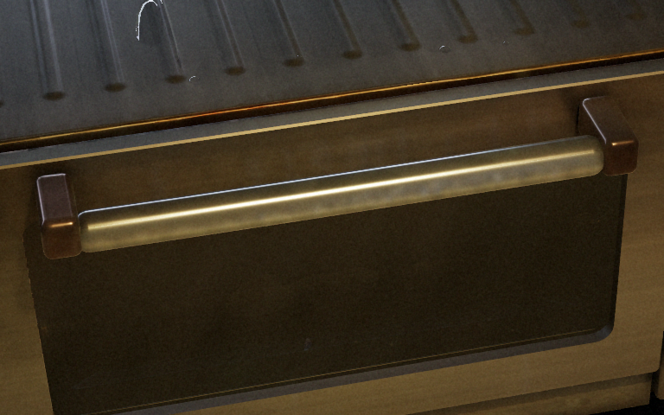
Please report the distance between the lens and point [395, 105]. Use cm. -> 79.5 centimeters.
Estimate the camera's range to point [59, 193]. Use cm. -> 75.8 centimeters.
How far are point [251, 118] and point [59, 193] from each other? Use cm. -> 9.5 centimeters.
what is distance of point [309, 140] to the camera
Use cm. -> 79.2 centimeters.
